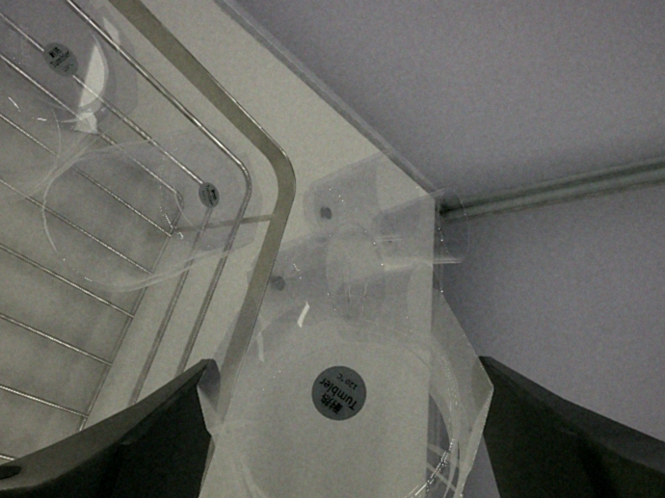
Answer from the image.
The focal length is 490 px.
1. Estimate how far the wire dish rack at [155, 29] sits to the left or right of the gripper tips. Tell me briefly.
Maybe 8.7 centimetres left.
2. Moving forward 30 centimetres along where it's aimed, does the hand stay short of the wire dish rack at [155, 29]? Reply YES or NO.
NO
